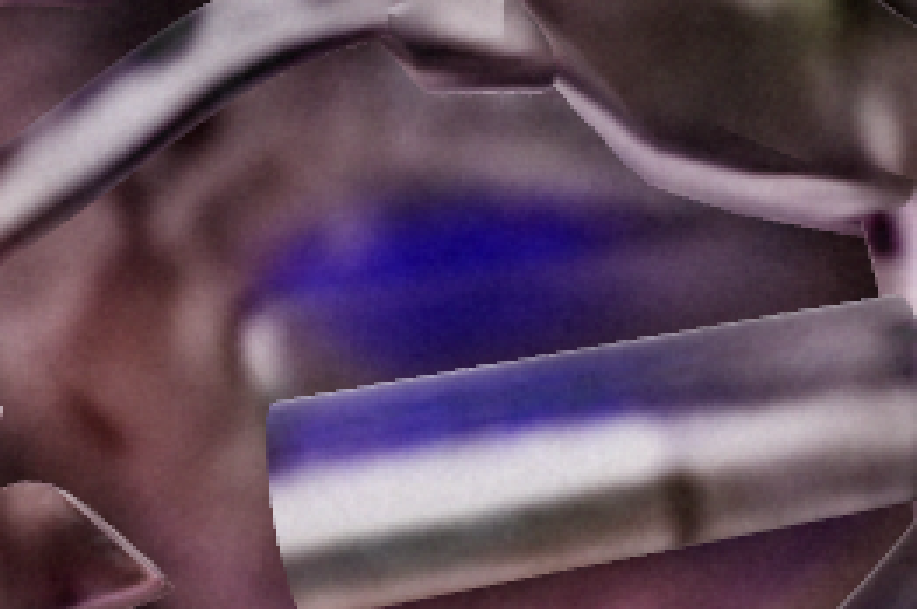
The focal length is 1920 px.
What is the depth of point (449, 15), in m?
0.23
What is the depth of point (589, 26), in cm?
22.0
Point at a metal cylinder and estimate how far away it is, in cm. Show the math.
Position in the image: (873, 411)
Edge pixels: (584, 348), (626, 559)
Size in the image = sqrt((626 - 584)^2 + (559 - 348)^2) = 215 px
True size ≈ 2.4 cm
Distance = focal length * true size / size in the image = 1920 * 2.4 / 215 = 21.4 cm
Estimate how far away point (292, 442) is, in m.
0.21
